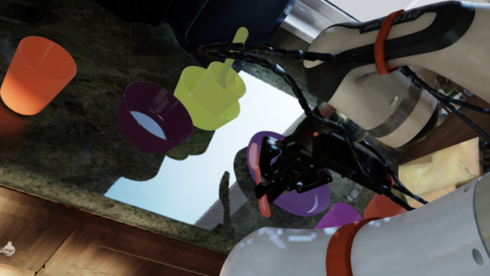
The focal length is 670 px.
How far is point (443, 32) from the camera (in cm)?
64.3
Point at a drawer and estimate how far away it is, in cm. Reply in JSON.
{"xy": [115, 258], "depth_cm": 100.2}
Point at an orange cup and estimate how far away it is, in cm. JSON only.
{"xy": [34, 67], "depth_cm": 90.1}
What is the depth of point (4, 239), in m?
0.925
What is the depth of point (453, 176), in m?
1.388
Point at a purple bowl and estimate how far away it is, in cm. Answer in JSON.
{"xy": [161, 125], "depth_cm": 106.5}
